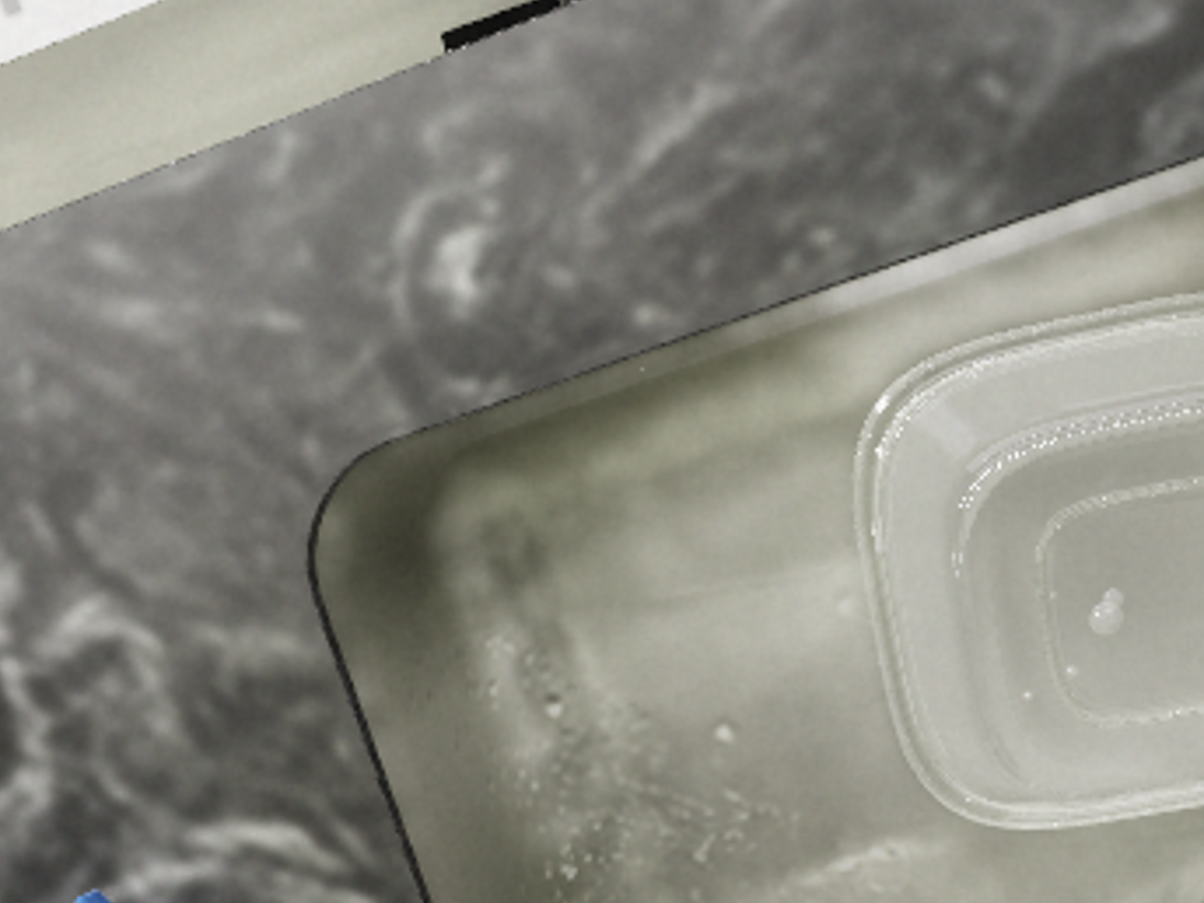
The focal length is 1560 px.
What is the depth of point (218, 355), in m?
0.402
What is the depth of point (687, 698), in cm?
53.9
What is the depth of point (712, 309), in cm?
38.4
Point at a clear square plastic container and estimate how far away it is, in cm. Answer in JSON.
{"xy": [1125, 565], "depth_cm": 46.1}
